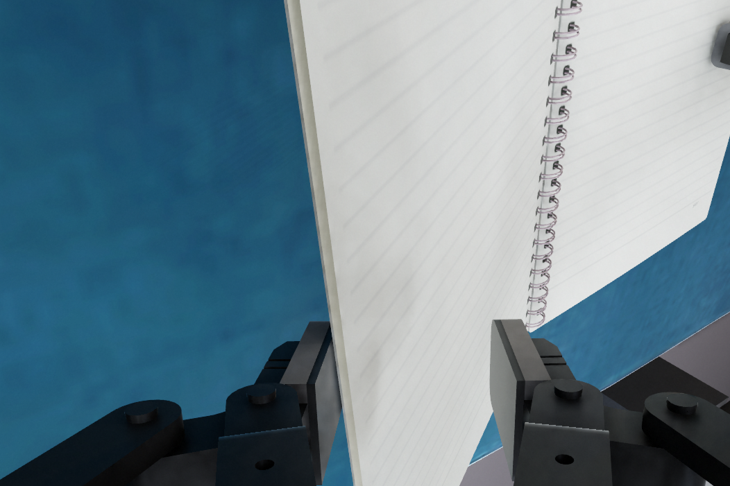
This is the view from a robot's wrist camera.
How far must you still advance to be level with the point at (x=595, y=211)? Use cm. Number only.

20.3

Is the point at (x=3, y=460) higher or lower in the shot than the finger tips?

lower

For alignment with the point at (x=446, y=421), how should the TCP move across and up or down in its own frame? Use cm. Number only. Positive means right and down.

(1.0, 5.3)

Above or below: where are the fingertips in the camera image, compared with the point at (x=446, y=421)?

above

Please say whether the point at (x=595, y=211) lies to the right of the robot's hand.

yes

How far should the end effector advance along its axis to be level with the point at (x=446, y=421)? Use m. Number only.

0.069

